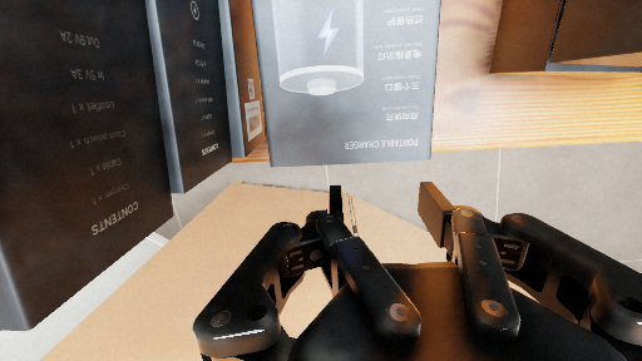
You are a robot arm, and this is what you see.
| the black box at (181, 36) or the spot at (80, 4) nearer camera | The spot at (80, 4). |
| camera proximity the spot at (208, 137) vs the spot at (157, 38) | The spot at (157, 38). |
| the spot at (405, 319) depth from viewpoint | 7.0cm. |
